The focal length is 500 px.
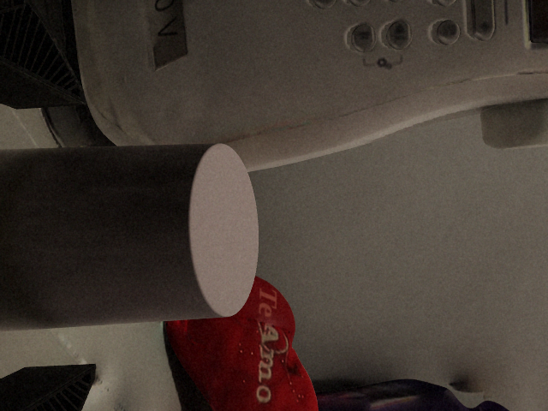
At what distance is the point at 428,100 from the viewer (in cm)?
22.1

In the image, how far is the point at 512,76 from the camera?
212 millimetres

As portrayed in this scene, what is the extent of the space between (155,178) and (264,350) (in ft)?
0.818

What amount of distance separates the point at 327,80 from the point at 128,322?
0.428 feet

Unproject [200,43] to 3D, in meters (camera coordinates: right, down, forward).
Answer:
(-0.033, -0.073, 0.225)

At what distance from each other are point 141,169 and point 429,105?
0.140 meters

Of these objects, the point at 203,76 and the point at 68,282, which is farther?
the point at 203,76

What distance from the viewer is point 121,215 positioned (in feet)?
0.447

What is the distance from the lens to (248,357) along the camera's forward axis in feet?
1.156

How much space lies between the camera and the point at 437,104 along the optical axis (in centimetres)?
22.5

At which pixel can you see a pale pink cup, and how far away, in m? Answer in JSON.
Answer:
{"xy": [109, 223], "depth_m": 0.137}

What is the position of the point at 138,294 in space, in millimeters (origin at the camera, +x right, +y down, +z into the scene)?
(-38, 25, 140)

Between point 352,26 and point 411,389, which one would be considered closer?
point 352,26

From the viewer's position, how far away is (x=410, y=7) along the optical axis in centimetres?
21.1

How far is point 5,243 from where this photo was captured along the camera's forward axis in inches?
5.68

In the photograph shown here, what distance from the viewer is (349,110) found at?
221mm

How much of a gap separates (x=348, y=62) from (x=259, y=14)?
0.045 m
